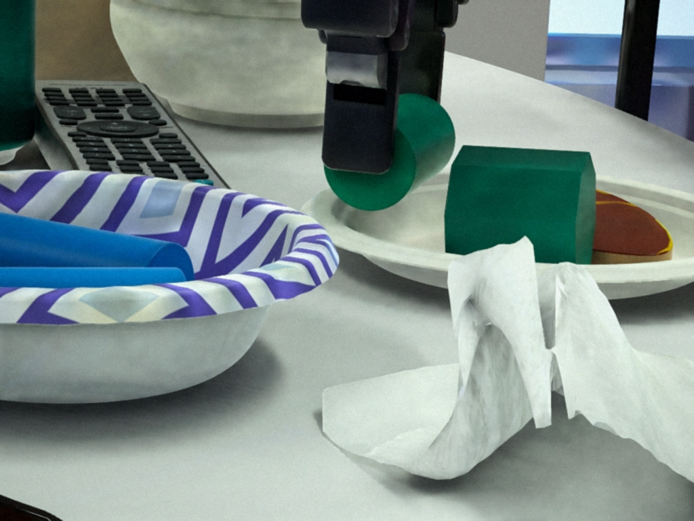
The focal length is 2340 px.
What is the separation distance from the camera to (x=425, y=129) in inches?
29.20

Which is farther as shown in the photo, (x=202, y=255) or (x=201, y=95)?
(x=201, y=95)

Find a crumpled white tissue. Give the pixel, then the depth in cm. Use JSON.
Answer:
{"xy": [562, 350], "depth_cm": 52.3}

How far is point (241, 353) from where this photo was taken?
0.606m

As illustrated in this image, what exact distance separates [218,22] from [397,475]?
0.427m

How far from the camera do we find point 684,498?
541mm

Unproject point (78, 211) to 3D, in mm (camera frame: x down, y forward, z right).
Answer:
(-14, 678, -78)

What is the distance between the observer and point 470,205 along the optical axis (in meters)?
0.698

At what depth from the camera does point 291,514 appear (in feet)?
1.699

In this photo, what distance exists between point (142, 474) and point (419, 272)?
0.632 feet

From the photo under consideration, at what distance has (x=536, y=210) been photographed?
69.3 cm

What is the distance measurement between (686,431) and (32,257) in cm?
18.4

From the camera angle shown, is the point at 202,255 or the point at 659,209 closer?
the point at 202,255

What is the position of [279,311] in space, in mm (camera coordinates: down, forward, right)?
(15, 690, -20)

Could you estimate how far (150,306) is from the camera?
55.0 centimetres

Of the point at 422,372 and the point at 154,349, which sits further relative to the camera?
the point at 422,372

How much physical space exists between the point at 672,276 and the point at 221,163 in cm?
26.1

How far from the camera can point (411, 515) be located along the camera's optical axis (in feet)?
1.708
